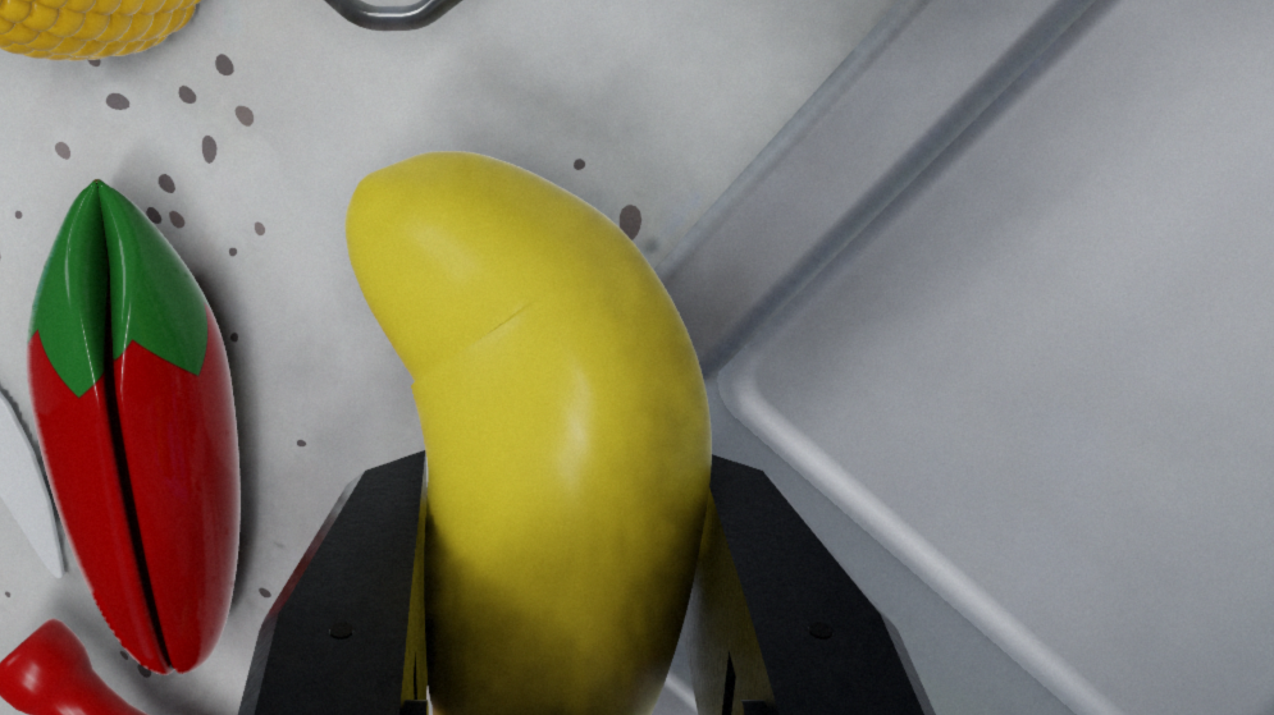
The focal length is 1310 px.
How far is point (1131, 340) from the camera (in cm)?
22.7
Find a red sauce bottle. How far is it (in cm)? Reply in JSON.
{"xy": [59, 669], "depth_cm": 23.0}
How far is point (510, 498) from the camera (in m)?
0.130
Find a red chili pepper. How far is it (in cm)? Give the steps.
Pixel: (104, 404)
Edges: (39, 446), (234, 407)
Apparent span = √((234 - 39)² + (446 - 407)²) = 199 px
Actual span ≈ 2.9 cm
Distance = focal length · actual span / apparent span = 1310 · 2.9 / 199 = 19.1 cm
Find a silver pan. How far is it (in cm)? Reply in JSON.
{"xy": [443, 4], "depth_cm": 14.9}
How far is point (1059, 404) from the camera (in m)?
0.236
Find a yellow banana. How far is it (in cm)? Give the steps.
Pixel: (567, 445)
Edges: (426, 456), (707, 405)
Apparent span = √((707 - 426)² + (456 - 405)²) = 286 px
Actual span ≈ 3.0 cm
Distance = focal length · actual span / apparent span = 1310 · 3.0 / 286 = 13.7 cm
